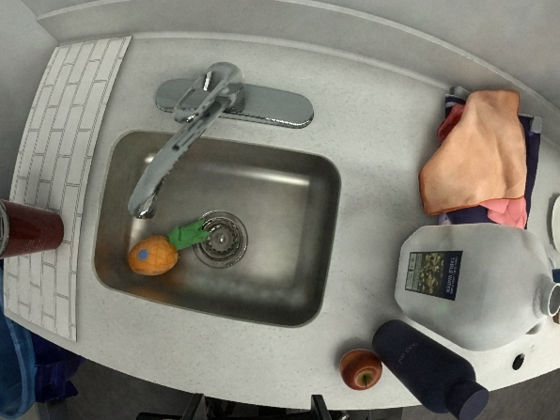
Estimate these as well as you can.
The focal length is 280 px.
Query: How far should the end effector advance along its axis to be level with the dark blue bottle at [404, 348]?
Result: 16.1 centimeters
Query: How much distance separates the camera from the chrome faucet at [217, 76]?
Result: 30.7 centimeters
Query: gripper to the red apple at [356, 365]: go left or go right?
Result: right
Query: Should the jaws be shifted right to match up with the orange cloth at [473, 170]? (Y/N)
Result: Y
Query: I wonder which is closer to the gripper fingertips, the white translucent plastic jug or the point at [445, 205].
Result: the white translucent plastic jug
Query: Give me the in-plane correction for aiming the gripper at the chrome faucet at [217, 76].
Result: 5.5 centimeters left, 29.7 centimeters up
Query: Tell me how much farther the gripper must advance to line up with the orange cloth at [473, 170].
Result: 18.7 centimeters
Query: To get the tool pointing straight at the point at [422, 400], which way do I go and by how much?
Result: 17.8 centimeters right, 8.4 centimeters down
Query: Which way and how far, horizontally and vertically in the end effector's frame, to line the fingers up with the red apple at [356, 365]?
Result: 13.4 centimeters right, 8.4 centimeters down
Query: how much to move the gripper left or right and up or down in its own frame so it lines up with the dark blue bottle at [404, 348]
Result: 18.5 centimeters right, 4.6 centimeters down
